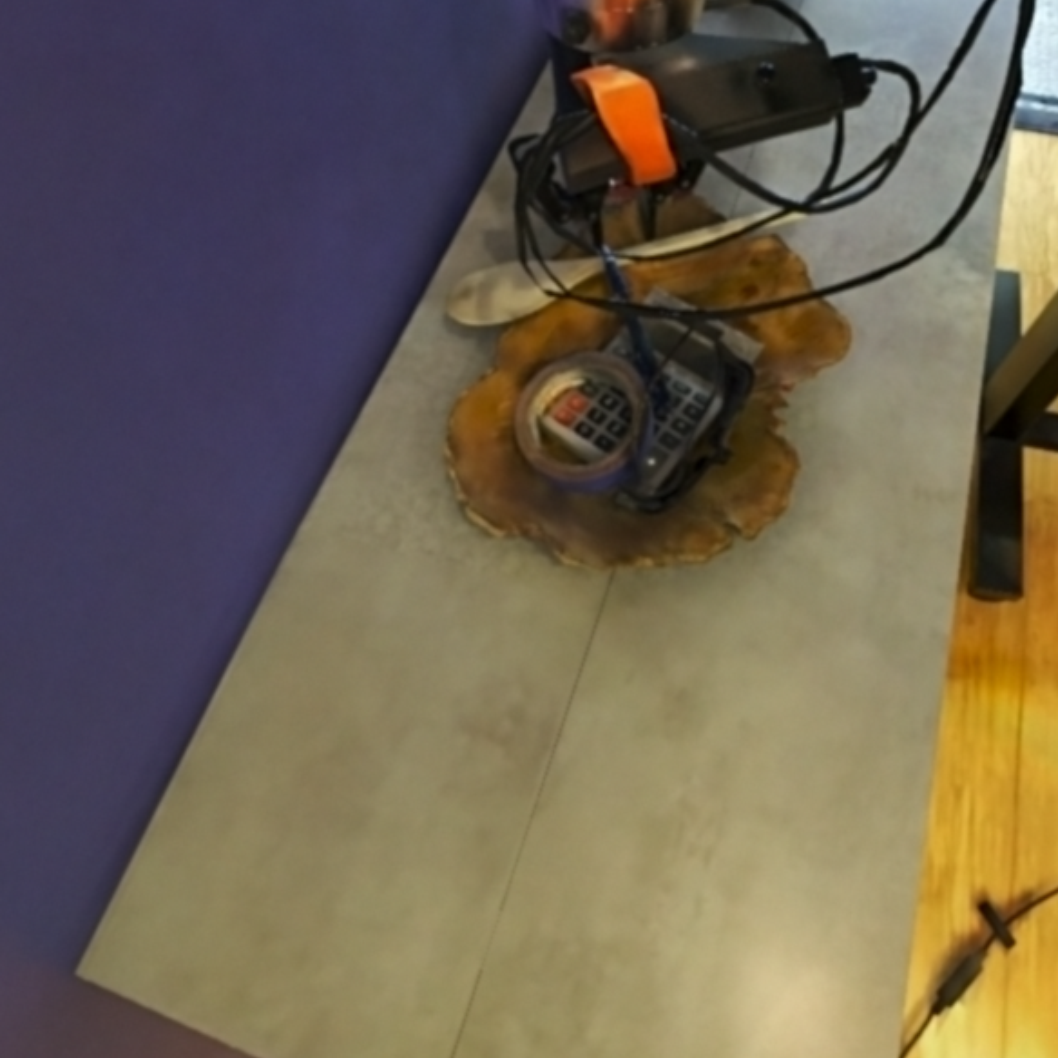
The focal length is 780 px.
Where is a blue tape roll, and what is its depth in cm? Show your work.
Pixel: (528, 441)
Endpoints: (565, 490), (588, 353)
Size in the image = √((588 - 565)² + (490 - 353)²) = 139 px
Physical size ≈ 9.9 cm
Distance from the camera = focal length × physical size / size in the image = 780 × 9.9 / 139 = 55.6 cm
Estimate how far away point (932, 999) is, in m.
1.030
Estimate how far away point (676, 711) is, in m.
0.491
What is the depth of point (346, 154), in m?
0.504
